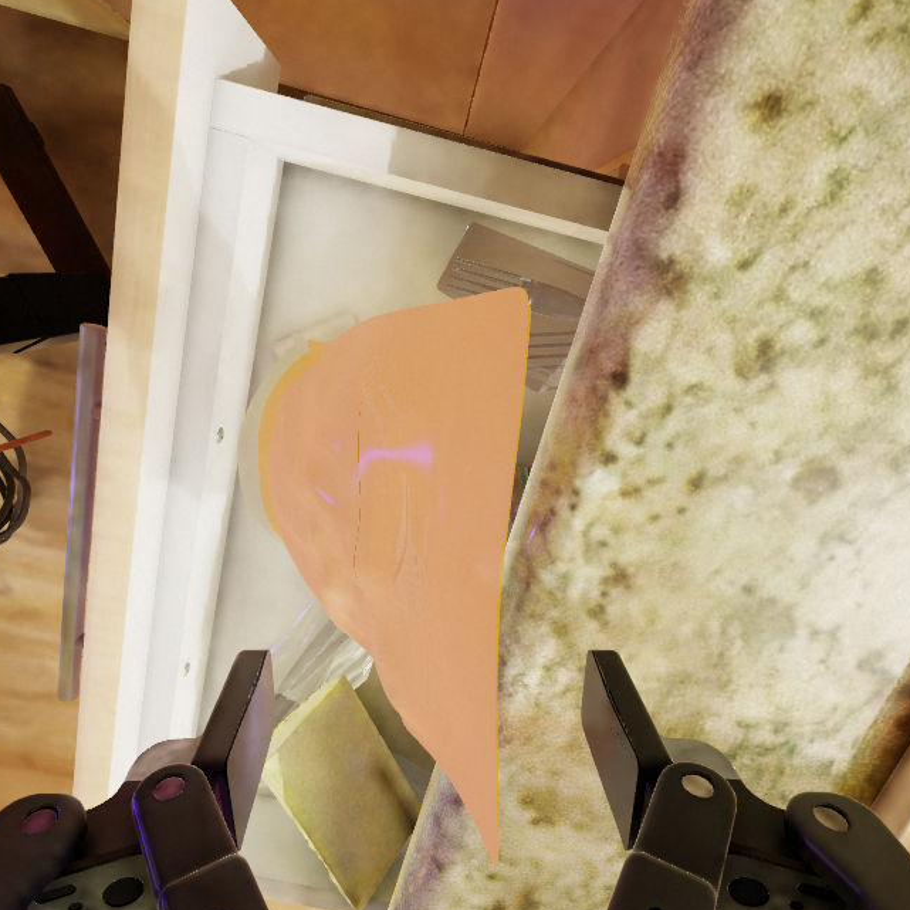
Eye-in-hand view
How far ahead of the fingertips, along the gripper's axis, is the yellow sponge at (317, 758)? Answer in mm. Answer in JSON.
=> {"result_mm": 139}
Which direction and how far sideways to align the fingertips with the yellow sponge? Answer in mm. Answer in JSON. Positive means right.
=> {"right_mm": -57}
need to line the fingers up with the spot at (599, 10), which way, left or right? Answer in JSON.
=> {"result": "right"}
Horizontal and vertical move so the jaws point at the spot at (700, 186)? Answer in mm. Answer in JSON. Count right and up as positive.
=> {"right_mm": 77, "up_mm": 115}
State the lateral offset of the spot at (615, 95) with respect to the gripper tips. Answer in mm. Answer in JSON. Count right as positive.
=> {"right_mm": 115}
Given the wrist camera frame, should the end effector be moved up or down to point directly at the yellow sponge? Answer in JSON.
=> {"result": "down"}
